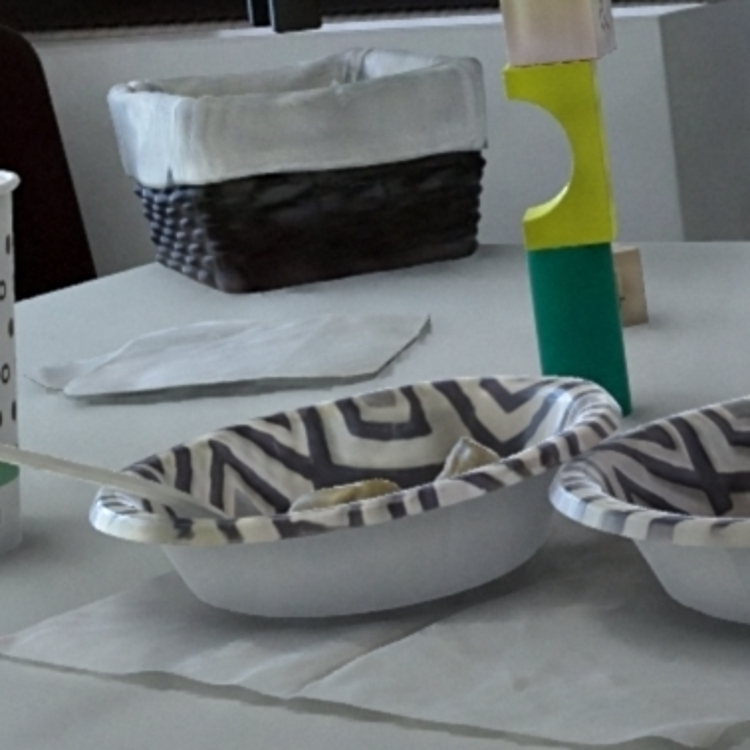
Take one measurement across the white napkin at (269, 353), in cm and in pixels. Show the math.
True size ≈ 12.5 cm
Endpoints: (103, 362), (410, 346)
Size in the image = √((410 - 103)² + (362 - 346)²) = 307 px
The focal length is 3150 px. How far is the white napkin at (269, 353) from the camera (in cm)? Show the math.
Distance from the camera = focal length · true size / size in the image = 3150 · 12.5 / 307 = 128.3 cm
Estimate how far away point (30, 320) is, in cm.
143.4
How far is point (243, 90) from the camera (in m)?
1.577
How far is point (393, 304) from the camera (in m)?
1.338
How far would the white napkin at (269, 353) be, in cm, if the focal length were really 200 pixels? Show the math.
Distance from the camera = focal length · true size / size in the image = 200 · 12.5 / 307 = 8.1 cm
